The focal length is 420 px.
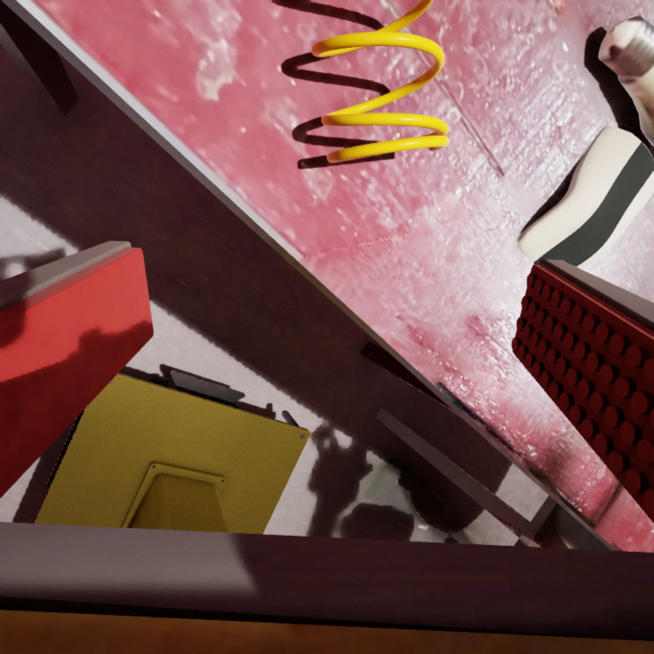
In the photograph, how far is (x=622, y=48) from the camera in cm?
23.0

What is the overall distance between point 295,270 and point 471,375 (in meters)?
1.029

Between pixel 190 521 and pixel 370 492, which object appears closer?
pixel 190 521

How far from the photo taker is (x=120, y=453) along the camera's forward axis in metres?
0.893

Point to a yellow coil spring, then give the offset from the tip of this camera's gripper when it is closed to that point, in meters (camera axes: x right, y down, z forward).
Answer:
(409,41), offset (0.027, -0.089, 0.039)

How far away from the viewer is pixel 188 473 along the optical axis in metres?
0.952

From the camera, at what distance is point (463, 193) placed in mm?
236

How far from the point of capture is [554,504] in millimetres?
927

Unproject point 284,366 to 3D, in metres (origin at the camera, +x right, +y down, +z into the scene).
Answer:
(-0.131, 0.123, 1.324)

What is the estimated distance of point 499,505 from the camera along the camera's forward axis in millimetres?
1021

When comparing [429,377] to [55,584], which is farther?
[429,377]

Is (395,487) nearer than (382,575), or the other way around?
(382,575)

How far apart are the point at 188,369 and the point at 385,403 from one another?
27.38 inches

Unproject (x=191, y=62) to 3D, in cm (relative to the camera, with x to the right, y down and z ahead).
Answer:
(-5.4, -10.5, 16.8)

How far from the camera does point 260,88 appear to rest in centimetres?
18.1

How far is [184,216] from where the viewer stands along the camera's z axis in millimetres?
1106

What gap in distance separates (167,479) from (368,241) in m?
0.863

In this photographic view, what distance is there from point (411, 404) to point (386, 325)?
139.2 centimetres
